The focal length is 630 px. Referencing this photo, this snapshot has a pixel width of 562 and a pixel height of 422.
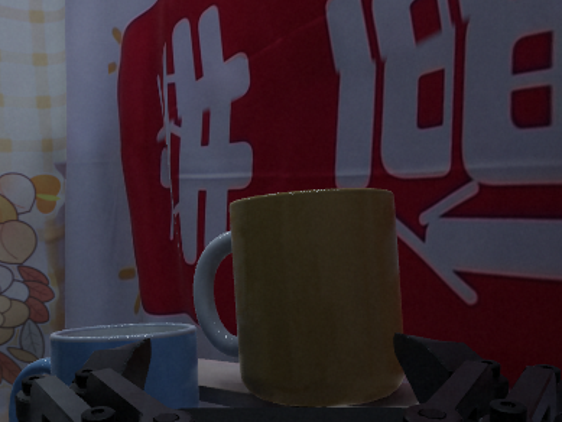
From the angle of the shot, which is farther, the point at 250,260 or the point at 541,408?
the point at 250,260

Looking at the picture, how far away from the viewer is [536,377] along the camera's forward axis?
0.145 metres

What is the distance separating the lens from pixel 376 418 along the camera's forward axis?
13.9cm

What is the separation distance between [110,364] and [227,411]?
52 mm

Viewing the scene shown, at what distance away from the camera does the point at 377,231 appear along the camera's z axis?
11.89 inches

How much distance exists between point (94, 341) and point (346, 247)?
12.8 cm

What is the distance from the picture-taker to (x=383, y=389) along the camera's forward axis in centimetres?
29.6

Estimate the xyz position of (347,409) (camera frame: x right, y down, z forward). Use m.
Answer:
(0.015, 0.045, 0.143)

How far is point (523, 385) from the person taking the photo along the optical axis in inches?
5.54

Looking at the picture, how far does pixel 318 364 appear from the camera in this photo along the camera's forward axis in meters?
0.286

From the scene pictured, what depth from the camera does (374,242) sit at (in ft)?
0.984

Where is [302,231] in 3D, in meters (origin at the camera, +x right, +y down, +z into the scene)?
(0.009, 0.010, 0.291)

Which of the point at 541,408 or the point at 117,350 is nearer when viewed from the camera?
the point at 541,408

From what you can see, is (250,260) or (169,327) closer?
(250,260)

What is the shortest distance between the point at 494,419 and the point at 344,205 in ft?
0.586

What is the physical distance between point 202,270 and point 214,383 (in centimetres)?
6.7

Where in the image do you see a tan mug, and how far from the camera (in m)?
(298, 314), 0.289 m

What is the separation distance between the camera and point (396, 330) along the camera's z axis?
307mm
